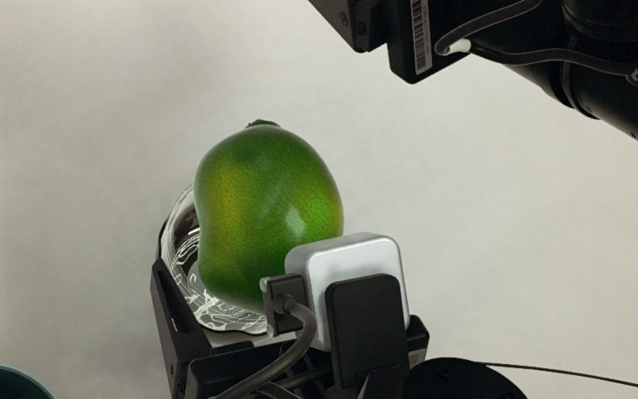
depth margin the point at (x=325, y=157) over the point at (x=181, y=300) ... 0.18 meters.
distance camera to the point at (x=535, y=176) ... 1.33 meters.
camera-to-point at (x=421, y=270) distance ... 1.30 meters.
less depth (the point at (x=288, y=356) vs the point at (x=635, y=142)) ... The point at (x=288, y=356).
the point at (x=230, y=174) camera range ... 1.10 meters.
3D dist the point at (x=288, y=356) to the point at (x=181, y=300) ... 0.18 meters.
